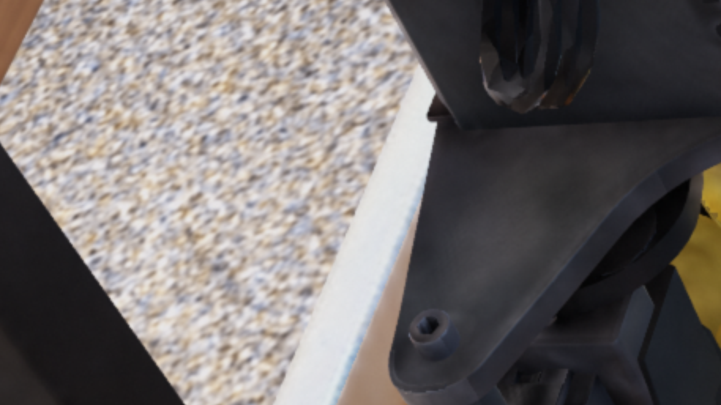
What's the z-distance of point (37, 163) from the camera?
Depth: 1562 millimetres.
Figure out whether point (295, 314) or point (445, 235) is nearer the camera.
point (445, 235)
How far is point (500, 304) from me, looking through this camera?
Depth: 325 millimetres.
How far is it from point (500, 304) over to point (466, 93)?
About 28 millimetres apart.
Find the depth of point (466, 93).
Somewhere near 341 millimetres.
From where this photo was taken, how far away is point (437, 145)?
It's 346 millimetres away.
